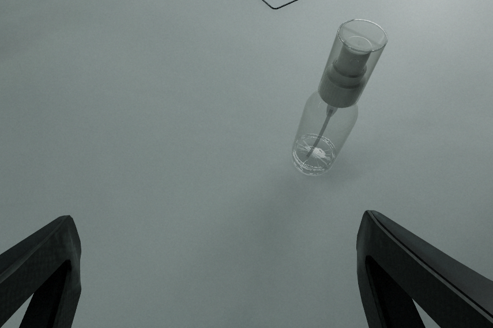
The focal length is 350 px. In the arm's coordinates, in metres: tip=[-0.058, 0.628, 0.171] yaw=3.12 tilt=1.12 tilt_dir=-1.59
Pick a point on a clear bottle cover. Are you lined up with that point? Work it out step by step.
Clear bottle cover: pixel (336, 84)
Spot straight below the gripper: (221, 301)
Offset right in the image ≈ 0.063 m
Offset up in the image ≈ 0.088 m
Image right, in the arm's axes = (cos(yaw), sin(yaw)) = (cos(3.12), sin(3.12)) = (-1.000, 0.022)
Image up, in the arm's axes = (-sin(yaw), cos(yaw)) = (-0.022, -1.000)
Move = offset right × image right + offset up × image up = 0.063 × (-1.000, 0.022) + 0.088 × (-0.022, -1.000) = (-0.065, -0.087) m
Target = tip + move = (-0.058, 0.628) + (-0.065, -0.087) = (-0.123, 0.541) m
Distance to move = √((-0.065)² + (-0.087)²) = 0.109 m
Lined up (within 0.02 m)? 0.109 ≥ 0.02, so no
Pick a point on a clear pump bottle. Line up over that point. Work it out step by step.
Clear pump bottle: pixel (319, 146)
Spot straight below the gripper: (221, 301)
Offset right in the image ≈ 0.064 m
Offset up in the image ≈ 0.082 m
Image right, in the arm's axes = (cos(yaw), sin(yaw)) = (cos(3.12), sin(3.12)) = (-1.000, 0.022)
Image up, in the arm's axes = (-sin(yaw), cos(yaw)) = (-0.022, -1.000)
Move = offset right × image right + offset up × image up = 0.064 × (-1.000, 0.022) + 0.082 × (-0.022, -1.000) = (-0.066, -0.081) m
Target = tip + move = (-0.058, 0.628) + (-0.066, -0.081) = (-0.124, 0.547) m
Distance to move = √((-0.066)² + (-0.081)²) = 0.104 m
Already lined up (within 0.02 m)? 0.104 ≥ 0.02, so no
